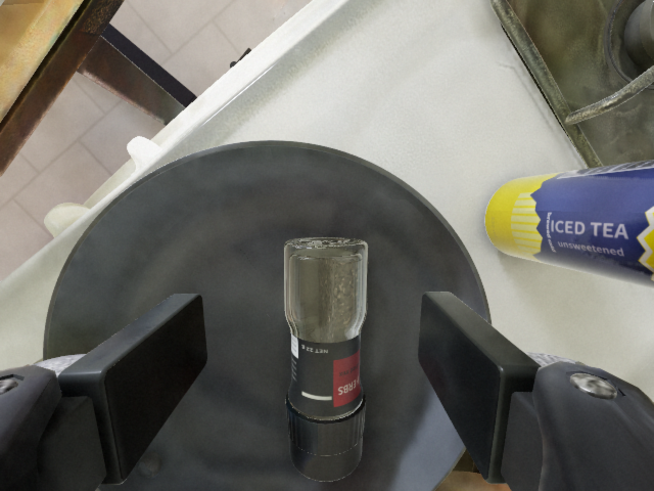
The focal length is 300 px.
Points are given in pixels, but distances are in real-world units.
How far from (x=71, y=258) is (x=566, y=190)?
233 mm

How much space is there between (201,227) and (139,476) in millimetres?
132

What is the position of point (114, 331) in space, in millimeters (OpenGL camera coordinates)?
(-113, -46, -160)

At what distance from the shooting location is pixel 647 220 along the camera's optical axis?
113 mm

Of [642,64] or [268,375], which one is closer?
[268,375]

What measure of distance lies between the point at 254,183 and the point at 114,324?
0.105 metres

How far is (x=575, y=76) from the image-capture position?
0.754 feet

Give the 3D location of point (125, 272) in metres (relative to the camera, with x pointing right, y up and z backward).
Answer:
(-0.104, -0.014, -0.154)

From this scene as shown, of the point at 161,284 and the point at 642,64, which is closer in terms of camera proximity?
the point at 161,284

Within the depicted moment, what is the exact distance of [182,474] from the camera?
16.8 cm

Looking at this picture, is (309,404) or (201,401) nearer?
(309,404)

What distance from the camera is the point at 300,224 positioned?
0.173 meters

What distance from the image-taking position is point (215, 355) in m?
0.180

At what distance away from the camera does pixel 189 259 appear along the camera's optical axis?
170mm

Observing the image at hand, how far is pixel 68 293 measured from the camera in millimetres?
131

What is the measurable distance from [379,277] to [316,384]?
0.231 feet

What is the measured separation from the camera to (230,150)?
125 mm
